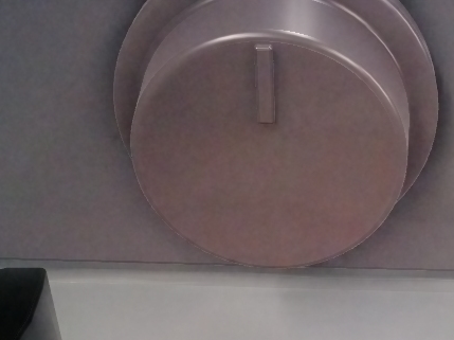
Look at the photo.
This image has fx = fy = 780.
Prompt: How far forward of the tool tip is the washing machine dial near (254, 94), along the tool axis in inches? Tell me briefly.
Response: Around 0.8 inches to go.

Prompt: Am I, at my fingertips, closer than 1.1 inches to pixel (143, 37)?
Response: No.

